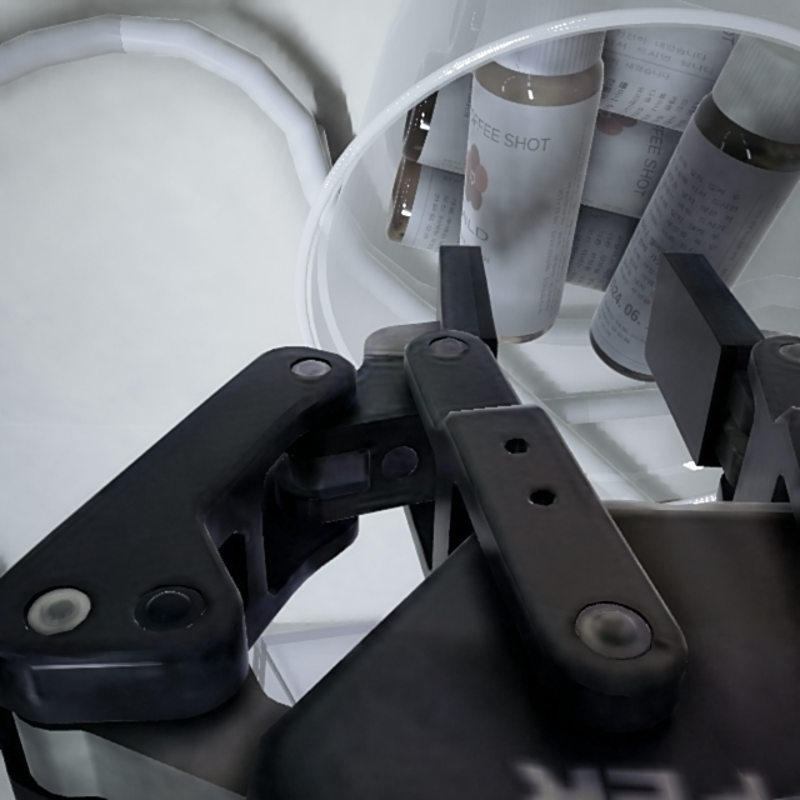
### Which direction along each gripper axis, and how far, to get the fingertips on the point at (530, 214)?
The end effector reaches the point at (530, 214) with its fingertips after moving 0.005 meters left, 0.009 meters up and 0.018 meters forward.

### Is the point at (208, 169) positioned less than 0.07 meters from the arm's fingertips? Yes or no?
no

### Which way is the point at (150, 351), left or right of the gripper jaws?
To reach the point at (150, 351), the hand has to go left.

### 0.2 meters forward along the gripper axis — would that still leave it short of the point at (150, 351)? Yes or no?
no

### Which way in the onboard image, up or down, gets the tool pointing at the point at (150, 351)?
Per the wrist feed, pointing the jaws at the point at (150, 351) needs a move down.

